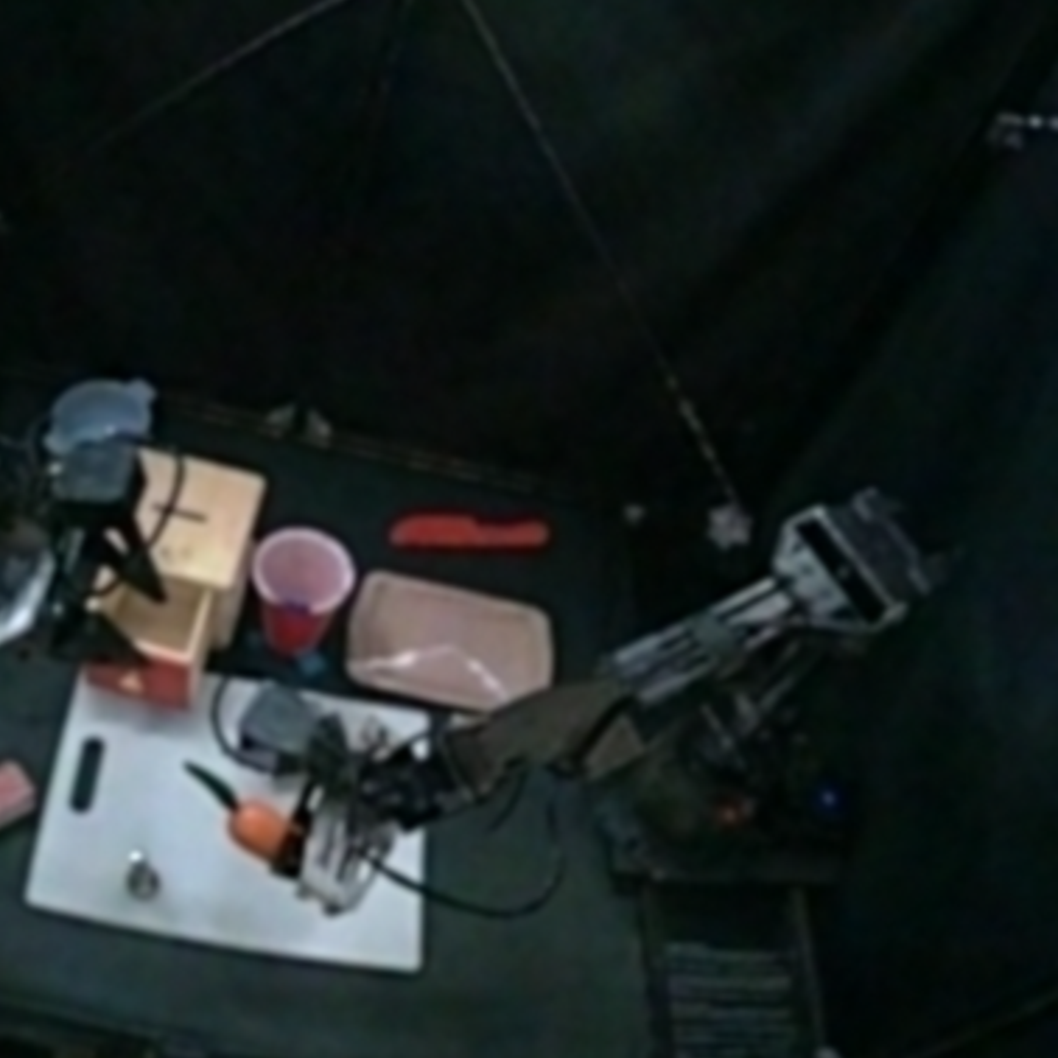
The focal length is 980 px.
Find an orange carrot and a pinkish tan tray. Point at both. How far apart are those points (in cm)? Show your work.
Orange carrot: at (244, 827), depth ≈ 64.0 cm
Pinkish tan tray: at (412, 622), depth ≈ 105.7 cm
Difference in the image plane ≈ 9.2 cm
Depth difference = 105.7 - 64.0 = 41.7 cm
Total distance = √(difference in the image plane² + depth difference²) = √(9.2² + 41.7²) = 42.7 cm
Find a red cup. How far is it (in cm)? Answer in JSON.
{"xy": [303, 577], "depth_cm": 97.3}
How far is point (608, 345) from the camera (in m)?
1.134
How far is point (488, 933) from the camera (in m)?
0.843
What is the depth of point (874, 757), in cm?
101.2
